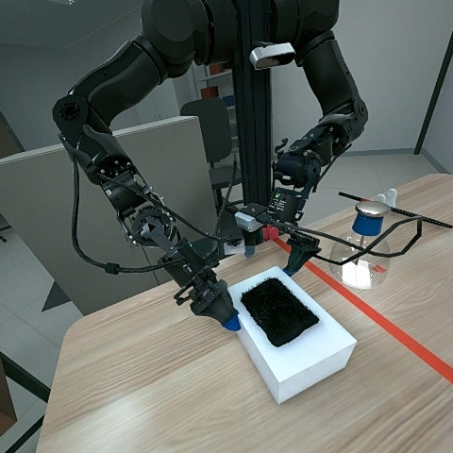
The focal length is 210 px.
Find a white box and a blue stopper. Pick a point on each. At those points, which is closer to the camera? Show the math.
White box: pixel (317, 352), depth ≈ 24.8 cm
Blue stopper: pixel (374, 216), depth ≈ 32.8 cm
Comparison: 24.8 < 32.8
Answer: white box
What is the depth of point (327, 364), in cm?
25.9
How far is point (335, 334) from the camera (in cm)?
26.2
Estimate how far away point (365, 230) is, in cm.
34.9
